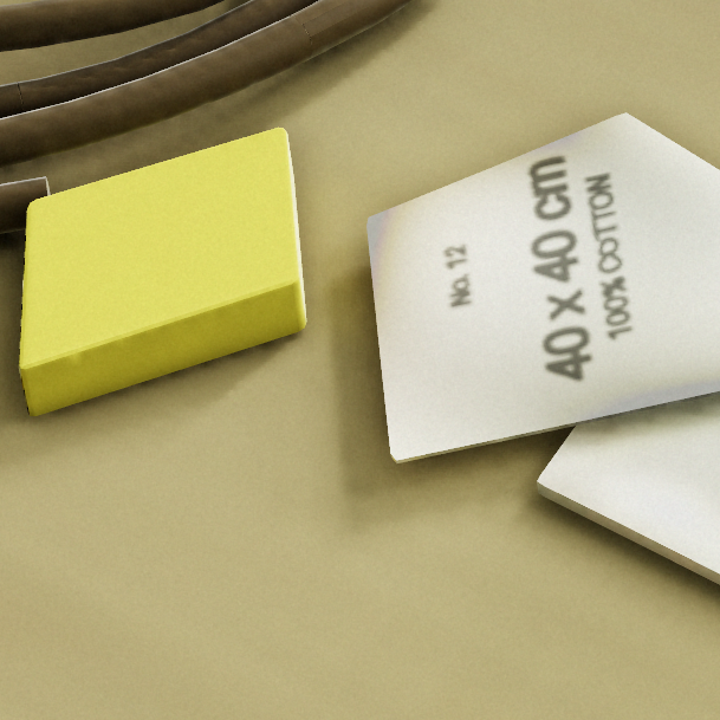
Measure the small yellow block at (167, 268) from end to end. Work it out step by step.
True size ≈ 3.5 cm
Endpoints: (21, 312), (298, 229)
Size in pixels = √((298 - 21)² + (312 - 229)²) = 289 px
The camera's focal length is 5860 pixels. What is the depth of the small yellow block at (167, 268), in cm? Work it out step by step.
Distance = focal length · true size / size in pixels = 5860 · 3.5 / 289 = 71.0 cm
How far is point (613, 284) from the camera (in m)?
0.700
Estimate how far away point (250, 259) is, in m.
0.701
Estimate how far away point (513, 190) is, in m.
0.711
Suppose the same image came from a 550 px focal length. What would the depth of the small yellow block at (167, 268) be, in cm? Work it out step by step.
Distance = focal length · true size / size in pixels = 550 · 3.5 / 289 = 6.7 cm
